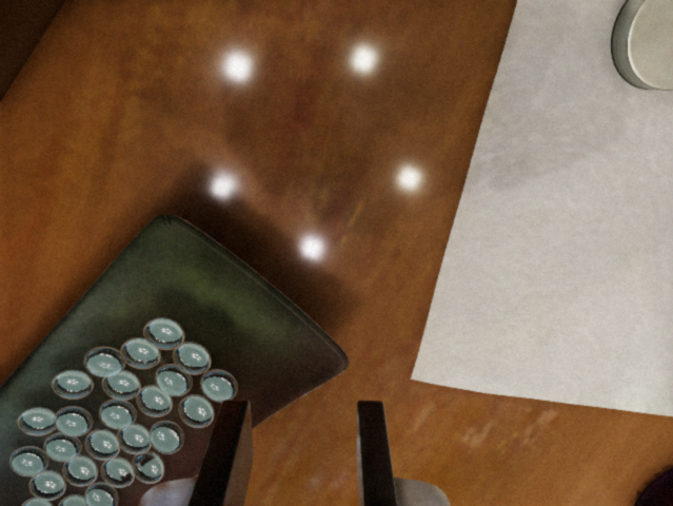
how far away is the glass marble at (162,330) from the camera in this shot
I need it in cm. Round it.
Approximately 23 cm
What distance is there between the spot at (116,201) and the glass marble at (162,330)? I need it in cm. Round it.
Approximately 6 cm
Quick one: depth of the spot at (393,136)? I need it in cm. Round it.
Approximately 22 cm
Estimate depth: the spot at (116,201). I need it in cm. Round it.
Approximately 23 cm
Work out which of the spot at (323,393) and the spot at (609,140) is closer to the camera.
The spot at (609,140)
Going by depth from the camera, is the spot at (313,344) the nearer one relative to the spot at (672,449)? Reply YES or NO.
YES
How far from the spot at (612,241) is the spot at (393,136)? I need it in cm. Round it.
Approximately 12 cm
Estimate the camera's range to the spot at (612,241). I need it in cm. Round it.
Approximately 24 cm
